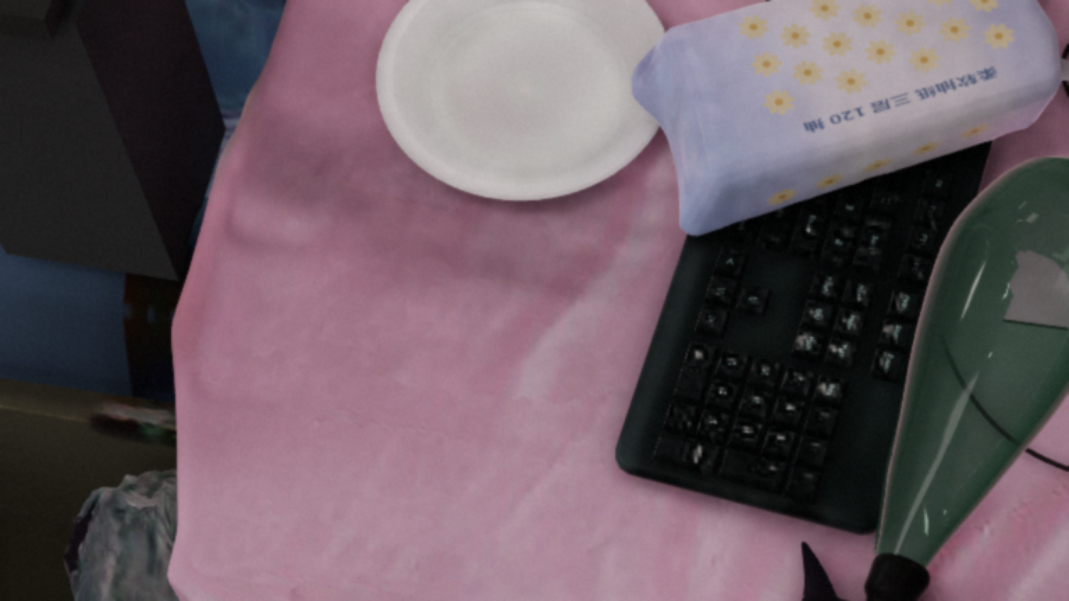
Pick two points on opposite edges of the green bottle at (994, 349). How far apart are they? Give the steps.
Physical size ≈ 21.6 cm
Edges: (953, 535), (1038, 157)
Size in the image = √((1038 - 953)² + (535 - 157)²) = 387 px
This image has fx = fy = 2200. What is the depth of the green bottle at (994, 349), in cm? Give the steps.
Distance from the camera = focal length × physical size / size in the image = 2200 × 21.6 / 387 = 122.8 cm
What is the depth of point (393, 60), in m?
1.332
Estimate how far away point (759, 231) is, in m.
1.275
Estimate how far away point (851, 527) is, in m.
1.185
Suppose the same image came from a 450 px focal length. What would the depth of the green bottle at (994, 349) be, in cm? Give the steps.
Distance from the camera = focal length × physical size / size in the image = 450 × 21.6 / 387 = 25.1 cm
